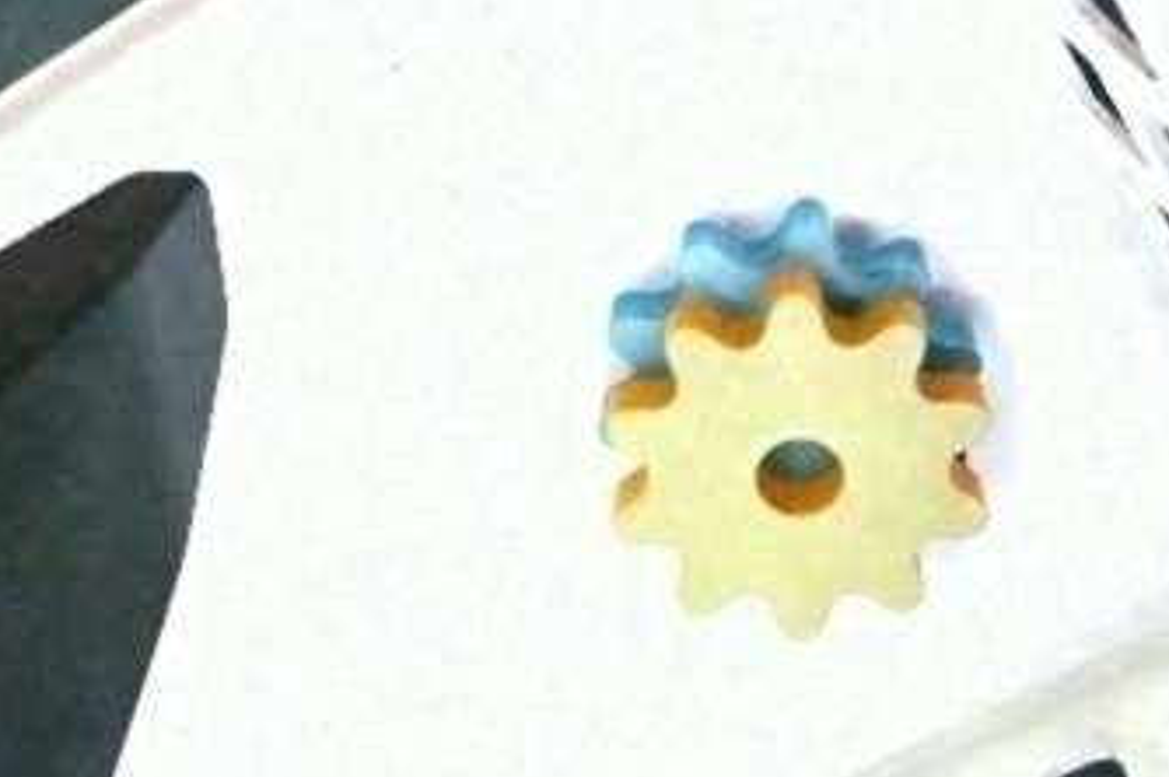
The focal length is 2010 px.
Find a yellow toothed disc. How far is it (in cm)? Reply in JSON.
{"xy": [848, 376], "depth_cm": 26.9}
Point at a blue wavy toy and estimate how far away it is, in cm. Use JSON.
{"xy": [638, 320], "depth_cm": 27.7}
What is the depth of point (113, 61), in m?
0.165
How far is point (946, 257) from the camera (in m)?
0.285
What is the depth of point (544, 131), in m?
0.278
